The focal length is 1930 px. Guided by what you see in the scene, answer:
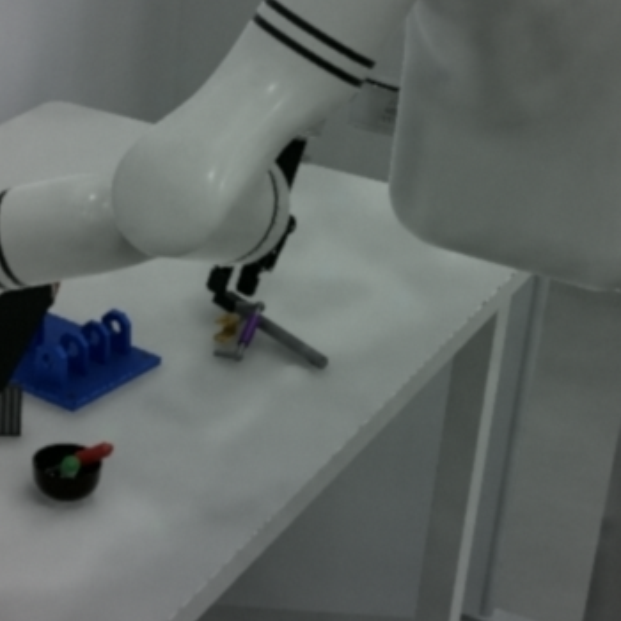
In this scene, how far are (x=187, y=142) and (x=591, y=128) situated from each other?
11.66 inches

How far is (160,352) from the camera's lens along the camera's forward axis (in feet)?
5.30

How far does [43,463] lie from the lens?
1.40 m

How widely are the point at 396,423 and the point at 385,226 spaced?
616 millimetres

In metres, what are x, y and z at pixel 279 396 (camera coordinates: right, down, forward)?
(-0.025, 0.070, 1.565)

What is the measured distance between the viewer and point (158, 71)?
2265mm

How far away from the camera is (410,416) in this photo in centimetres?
248.5

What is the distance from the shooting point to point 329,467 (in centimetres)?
148.4

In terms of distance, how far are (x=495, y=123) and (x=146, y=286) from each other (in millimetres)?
600

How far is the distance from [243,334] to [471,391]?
0.43 meters

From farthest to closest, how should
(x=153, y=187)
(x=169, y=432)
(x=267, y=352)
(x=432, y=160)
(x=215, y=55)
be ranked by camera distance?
(x=215, y=55)
(x=267, y=352)
(x=169, y=432)
(x=432, y=160)
(x=153, y=187)

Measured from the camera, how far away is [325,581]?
8.489 ft

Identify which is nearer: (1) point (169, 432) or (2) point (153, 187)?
(2) point (153, 187)

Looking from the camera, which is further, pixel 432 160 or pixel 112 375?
pixel 112 375

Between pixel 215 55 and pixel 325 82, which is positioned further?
pixel 215 55

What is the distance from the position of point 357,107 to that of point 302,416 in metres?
0.25

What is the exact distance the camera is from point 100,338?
155.4 cm

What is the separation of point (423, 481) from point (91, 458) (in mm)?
1194

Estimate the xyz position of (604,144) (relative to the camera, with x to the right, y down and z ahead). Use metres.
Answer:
(0.178, -0.101, 1.178)

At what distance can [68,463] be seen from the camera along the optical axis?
4.420ft

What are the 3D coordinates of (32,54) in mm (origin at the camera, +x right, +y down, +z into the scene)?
(-305, -281, 2104)

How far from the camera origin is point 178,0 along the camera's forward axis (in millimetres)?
2236

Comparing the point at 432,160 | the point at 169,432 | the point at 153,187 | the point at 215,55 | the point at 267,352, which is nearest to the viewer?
the point at 153,187
